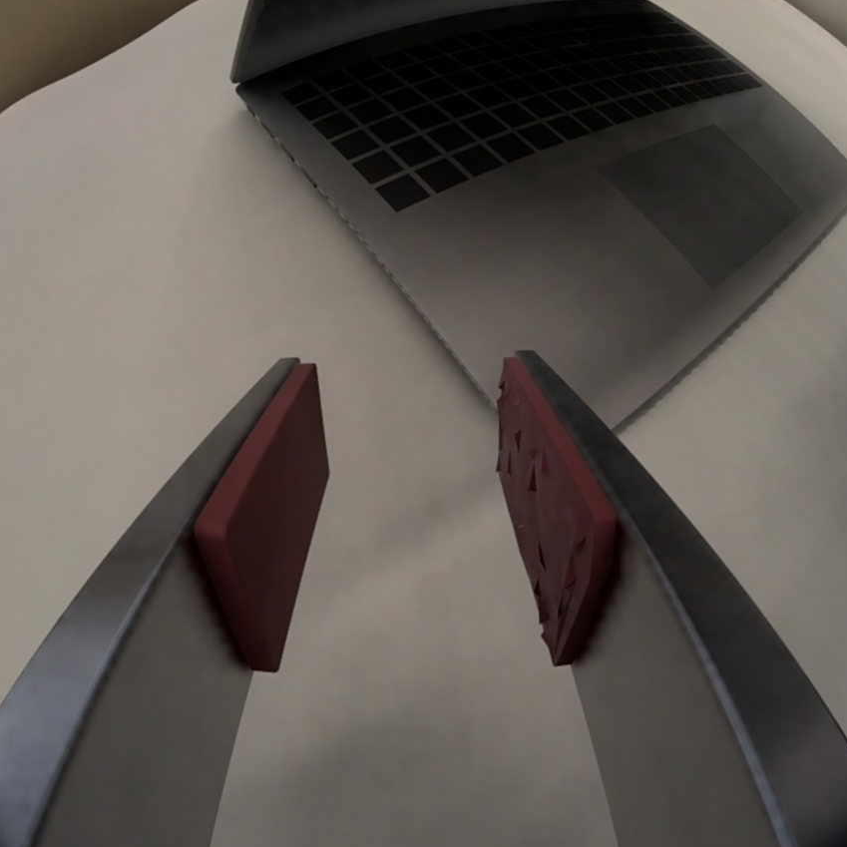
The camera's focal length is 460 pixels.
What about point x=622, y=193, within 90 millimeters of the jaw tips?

No.

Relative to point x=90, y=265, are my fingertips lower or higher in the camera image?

Lower.

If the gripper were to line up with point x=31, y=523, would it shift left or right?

left

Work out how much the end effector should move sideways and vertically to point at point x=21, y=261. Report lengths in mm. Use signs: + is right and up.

-211, 33

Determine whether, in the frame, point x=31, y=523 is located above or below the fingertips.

Below.

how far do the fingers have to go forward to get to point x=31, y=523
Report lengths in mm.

36

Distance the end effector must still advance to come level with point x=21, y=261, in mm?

127

